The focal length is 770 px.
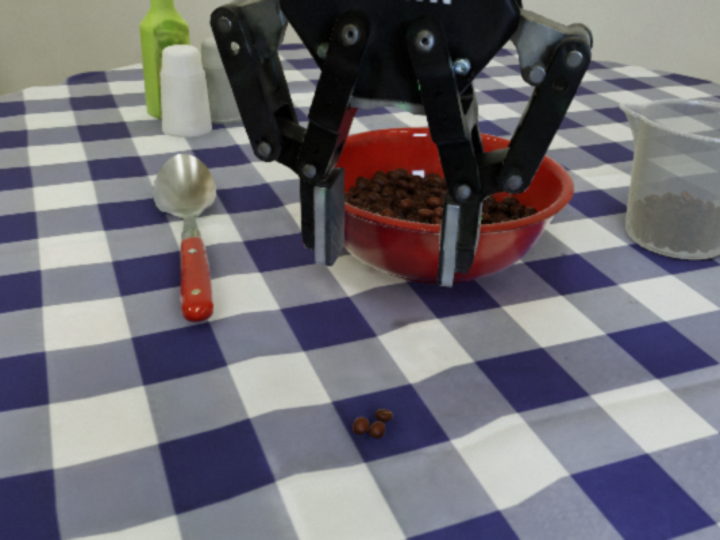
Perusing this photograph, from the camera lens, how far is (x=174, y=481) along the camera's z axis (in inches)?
12.51

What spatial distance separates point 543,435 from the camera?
34.8 centimetres

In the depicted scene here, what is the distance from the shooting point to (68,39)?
114.9cm

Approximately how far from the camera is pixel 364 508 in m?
0.31

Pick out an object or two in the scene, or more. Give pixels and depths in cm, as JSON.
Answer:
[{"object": "translucent container", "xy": [667, 212], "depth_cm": 48.6}, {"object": "white shaker", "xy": [187, 69], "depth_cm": 64.7}, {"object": "spoon", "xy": [197, 189], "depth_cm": 55.2}]

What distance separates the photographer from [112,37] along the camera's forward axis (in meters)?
1.14

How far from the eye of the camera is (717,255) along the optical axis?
0.51 meters

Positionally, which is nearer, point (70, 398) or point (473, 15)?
point (473, 15)

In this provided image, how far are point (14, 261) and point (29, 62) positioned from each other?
2.667ft

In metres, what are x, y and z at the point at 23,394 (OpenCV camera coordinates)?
(-0.157, 0.058, 0.363)

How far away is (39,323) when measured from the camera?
16.34 inches

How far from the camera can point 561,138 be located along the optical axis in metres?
0.70

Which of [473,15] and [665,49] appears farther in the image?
[665,49]

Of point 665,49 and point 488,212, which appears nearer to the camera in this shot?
point 488,212

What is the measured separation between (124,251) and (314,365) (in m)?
0.17

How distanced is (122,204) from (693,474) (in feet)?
1.32

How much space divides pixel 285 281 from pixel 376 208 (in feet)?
0.29

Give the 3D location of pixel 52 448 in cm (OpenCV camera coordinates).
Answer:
(-13.2, 7.6, 33.2)
